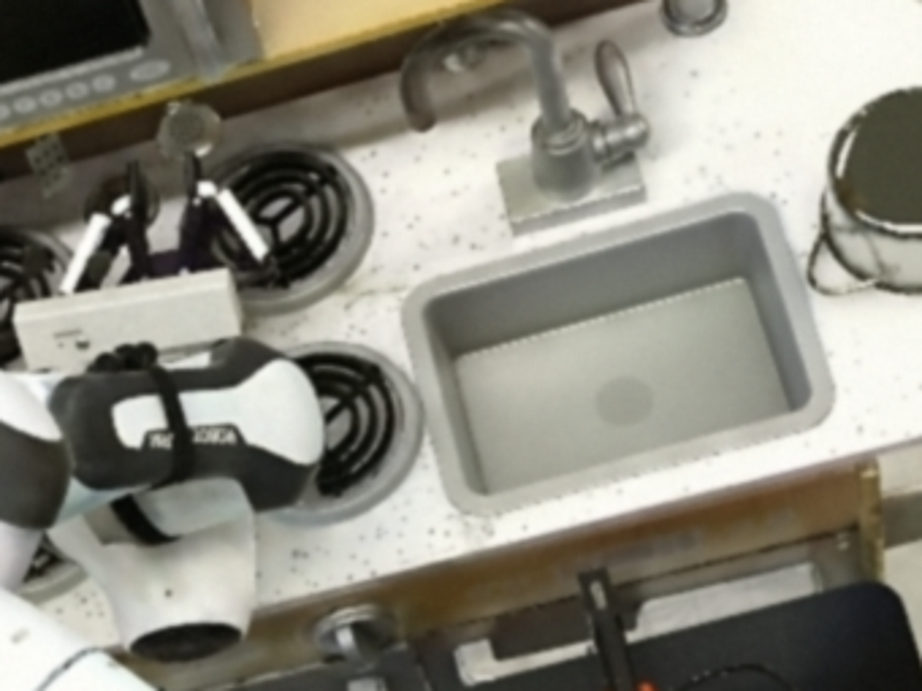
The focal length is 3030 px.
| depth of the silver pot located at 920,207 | 1.9 m |
